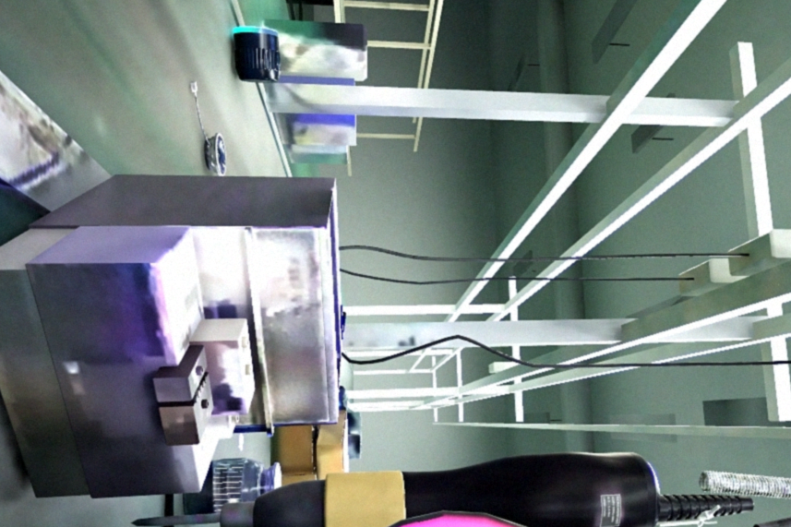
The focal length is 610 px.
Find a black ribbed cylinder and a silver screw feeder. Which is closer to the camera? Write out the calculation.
Black ribbed cylinder: pixel (255, 41), depth ≈ 79.9 cm
Silver screw feeder: pixel (192, 280), depth ≈ 30.1 cm
Comparison: 30.1 < 79.9
Closer: silver screw feeder
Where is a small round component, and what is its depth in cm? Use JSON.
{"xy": [213, 143], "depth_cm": 65.1}
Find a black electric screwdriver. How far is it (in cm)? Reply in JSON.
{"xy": [569, 490], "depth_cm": 27.7}
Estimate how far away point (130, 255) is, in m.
0.260
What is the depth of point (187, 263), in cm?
29.3
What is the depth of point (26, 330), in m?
0.258
